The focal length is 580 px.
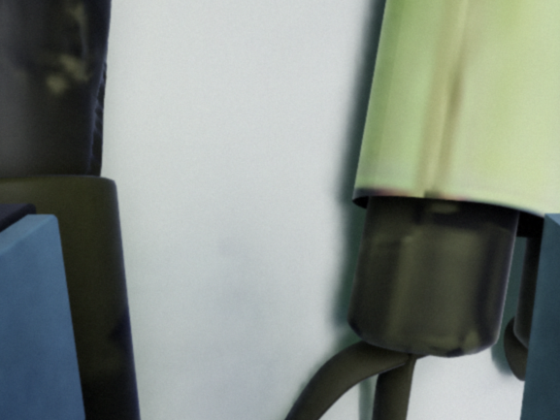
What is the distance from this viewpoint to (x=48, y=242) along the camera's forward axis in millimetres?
66

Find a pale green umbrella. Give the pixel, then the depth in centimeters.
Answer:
(438, 269), 13.6 centimeters

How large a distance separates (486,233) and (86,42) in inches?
3.81

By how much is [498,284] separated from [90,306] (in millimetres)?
94

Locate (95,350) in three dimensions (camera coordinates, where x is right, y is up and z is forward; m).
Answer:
(-0.033, -0.025, 0.105)

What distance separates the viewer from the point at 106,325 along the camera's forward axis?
108mm

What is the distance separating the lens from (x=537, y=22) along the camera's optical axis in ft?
0.43

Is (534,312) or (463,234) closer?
(534,312)

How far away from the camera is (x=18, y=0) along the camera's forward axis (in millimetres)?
99

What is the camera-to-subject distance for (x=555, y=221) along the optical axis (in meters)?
0.06

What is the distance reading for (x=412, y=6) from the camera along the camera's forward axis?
0.473 ft

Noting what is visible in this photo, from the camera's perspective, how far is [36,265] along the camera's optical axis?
0.208 feet

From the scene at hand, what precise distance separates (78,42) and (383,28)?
0.272 feet

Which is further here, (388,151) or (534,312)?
(388,151)

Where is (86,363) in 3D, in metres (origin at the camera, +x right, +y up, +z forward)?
(-0.034, -0.027, 0.103)

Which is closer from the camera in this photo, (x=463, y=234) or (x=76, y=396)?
(x=76, y=396)

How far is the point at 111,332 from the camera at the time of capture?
0.11 m
